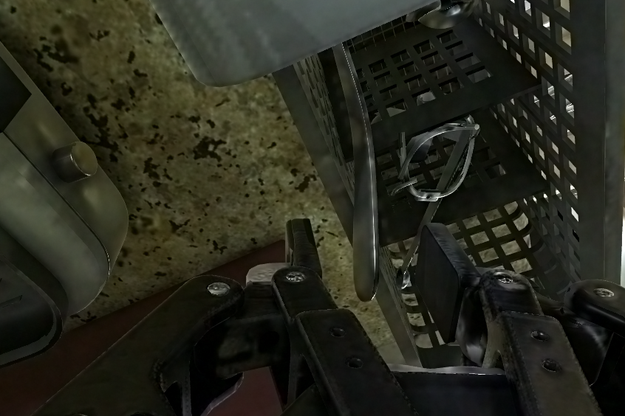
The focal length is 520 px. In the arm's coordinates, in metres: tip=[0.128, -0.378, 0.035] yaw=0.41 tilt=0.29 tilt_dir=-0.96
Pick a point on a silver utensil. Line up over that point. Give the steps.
Silver utensil: at (363, 130)
Spot straight below the gripper: (358, 231)
Error right in the image ≈ 0.001 m
Error up in the image ≈ 0.026 m
Image right, in the arm's axes = (cos(yaw), sin(yaw)) = (cos(0.41), sin(0.41)) = (0.917, 0.399)
Image up, in the arm's axes = (-sin(yaw), cos(yaw)) = (-0.399, 0.917)
Move = error right × image right + error up × image up = 0.001 × (0.917, 0.399) + 0.026 × (-0.399, 0.917) = (-0.009, 0.024) m
Goal = tip + move = (0.128, -0.378) + (-0.009, 0.024) = (0.119, -0.354) m
Distance to move = √((-0.009)² + 0.024²) = 0.026 m
Lined up before moving (within 0.02 m)? 0.026 ≥ 0.02, so no
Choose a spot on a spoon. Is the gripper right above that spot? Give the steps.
Spoon: at (454, 11)
Spot straight below the gripper: (358, 231)
Error right in the image ≈ 0.055 m
Error up in the image ≈ 0.039 m
Image right, in the arm's axes = (cos(yaw), sin(yaw)) = (cos(0.41), sin(0.41)) = (0.917, 0.399)
Image up, in the arm's axes = (-sin(yaw), cos(yaw)) = (-0.399, 0.917)
Move = error right × image right + error up × image up = 0.055 × (0.917, 0.399) + 0.039 × (-0.399, 0.917) = (0.035, 0.058) m
Goal = tip + move = (0.128, -0.378) + (0.035, 0.058) = (0.163, -0.320) m
Distance to move = √(0.035² + 0.058²) = 0.068 m
Lined up (within 0.02 m)? 0.068 ≥ 0.02, so no
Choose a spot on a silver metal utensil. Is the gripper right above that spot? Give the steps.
Silver metal utensil: at (421, 148)
Spot straight below the gripper: (358, 231)
Error right in the image ≈ 0.043 m
Error up in the image ≈ -0.010 m (measured in the arm's xy plane; from this camera angle, the point appears above the landing spot)
Image right, in the arm's axes = (cos(yaw), sin(yaw)) = (cos(0.41), sin(0.41)) = (0.917, 0.399)
Image up, in the arm's axes = (-sin(yaw), cos(yaw)) = (-0.399, 0.917)
Move = error right × image right + error up × image up = 0.043 × (0.917, 0.399) + (-0.010) × (-0.399, 0.917) = (0.043, 0.008) m
Goal = tip + move = (0.128, -0.378) + (0.043, 0.008) = (0.171, -0.370) m
Distance to move = √(0.043² + 0.008²) = 0.044 m
Lined up (within 0.02 m)? 0.044 ≥ 0.02, so no
